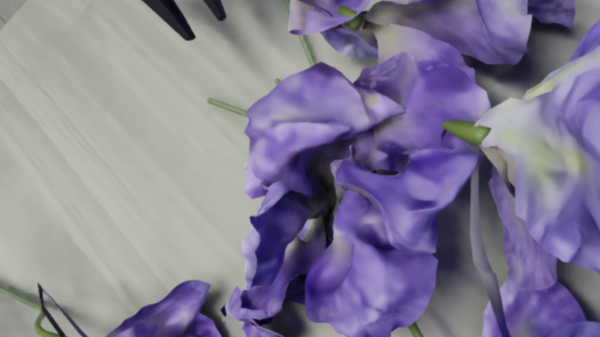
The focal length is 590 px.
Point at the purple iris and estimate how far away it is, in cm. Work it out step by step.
Position in the image: (406, 105)
Endpoints: (333, 328), (376, 66)
Span in pixels = √((376 − 333)² + (328 − 66)²) = 266 px
Physical span ≈ 11.8 cm
Distance = focal length × physical span / span in pixels = 590 × 11.8 / 266 = 26.2 cm
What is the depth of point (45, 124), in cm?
46.5
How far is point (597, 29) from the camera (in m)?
0.23
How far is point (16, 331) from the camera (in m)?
0.40
